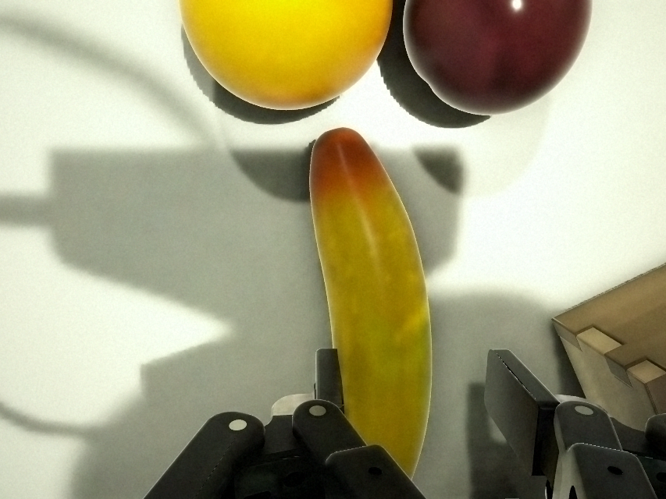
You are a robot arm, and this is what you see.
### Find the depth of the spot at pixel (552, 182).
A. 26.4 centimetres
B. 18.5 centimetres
B. 18.5 centimetres

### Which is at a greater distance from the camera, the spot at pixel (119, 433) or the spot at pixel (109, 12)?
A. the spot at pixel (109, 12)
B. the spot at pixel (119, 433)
B. the spot at pixel (119, 433)

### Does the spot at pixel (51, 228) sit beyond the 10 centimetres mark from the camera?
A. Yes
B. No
A. Yes

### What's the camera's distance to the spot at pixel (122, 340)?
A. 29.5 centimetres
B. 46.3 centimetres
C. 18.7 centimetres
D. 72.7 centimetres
C. 18.7 centimetres

